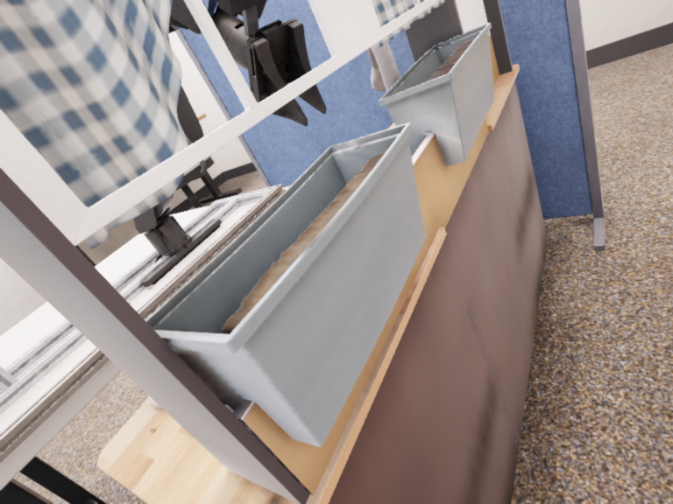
Operator: Quick one: depth of the point at <10, 194>? Reply in plain English.
Robot: Roughly 145 mm.
Operator: What's the depth to the point at <257, 45>? Reply in plain English.
Robot: Estimated at 480 mm.
Operator: Work out how far the point at <295, 284> is from the camera's viewpoint. Reply in plain English.
Robot: Looks like 201 mm.
Operator: I'm wondering how far the point at <257, 45> is from the point at <53, 165>. Reply in plain English.
Robot: Close to 385 mm.
Operator: Give the depth of the point at <195, 423> relative to the camera. Reply in plain English.
Robot: Maybe 248 mm.
Operator: please estimate depth for the point at <53, 165>
Reply in plain English.
Robot: Close to 172 mm.
Operator: What's the camera depth reading for the point at <556, 34>? Reply in plain English.
Robot: 889 mm.
